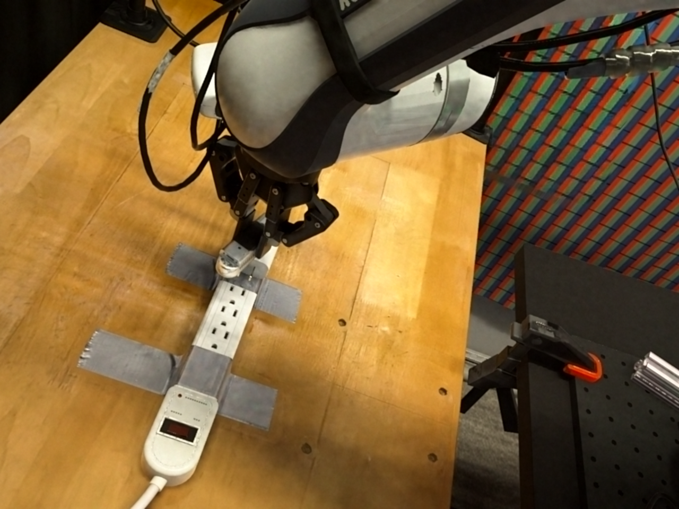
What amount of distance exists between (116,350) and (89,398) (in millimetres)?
55

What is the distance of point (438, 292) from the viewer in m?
0.81

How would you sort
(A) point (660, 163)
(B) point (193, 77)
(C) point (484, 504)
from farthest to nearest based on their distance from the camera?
(C) point (484, 504) > (A) point (660, 163) > (B) point (193, 77)

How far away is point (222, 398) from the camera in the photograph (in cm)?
63.2

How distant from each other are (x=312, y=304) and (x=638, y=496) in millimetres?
377

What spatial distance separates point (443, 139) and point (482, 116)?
0.08 m

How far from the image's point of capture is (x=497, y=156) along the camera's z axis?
4.195 ft

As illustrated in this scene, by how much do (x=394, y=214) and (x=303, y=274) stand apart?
0.18 m

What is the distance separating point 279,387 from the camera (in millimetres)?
660

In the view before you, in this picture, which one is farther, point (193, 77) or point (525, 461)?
point (525, 461)

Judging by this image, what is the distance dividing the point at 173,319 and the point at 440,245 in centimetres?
37.2

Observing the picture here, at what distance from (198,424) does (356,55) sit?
0.39 m

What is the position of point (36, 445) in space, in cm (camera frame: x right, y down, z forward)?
(-25.5, 16.1, 55.2)

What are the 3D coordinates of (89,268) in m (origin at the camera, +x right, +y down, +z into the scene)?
(-0.258, 0.015, 0.677)

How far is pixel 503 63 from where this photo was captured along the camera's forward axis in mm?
327

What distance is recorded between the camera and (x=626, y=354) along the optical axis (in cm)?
73.1

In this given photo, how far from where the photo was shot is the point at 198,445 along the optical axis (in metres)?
0.57

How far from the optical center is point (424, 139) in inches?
16.32

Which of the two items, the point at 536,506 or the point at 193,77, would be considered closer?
the point at 193,77

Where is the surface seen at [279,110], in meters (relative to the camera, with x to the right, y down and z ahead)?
(-0.031, -0.074, 0.337)

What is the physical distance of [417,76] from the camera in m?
0.30

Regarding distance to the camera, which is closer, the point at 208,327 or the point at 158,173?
the point at 208,327

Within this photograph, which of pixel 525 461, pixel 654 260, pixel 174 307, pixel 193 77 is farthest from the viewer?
pixel 654 260
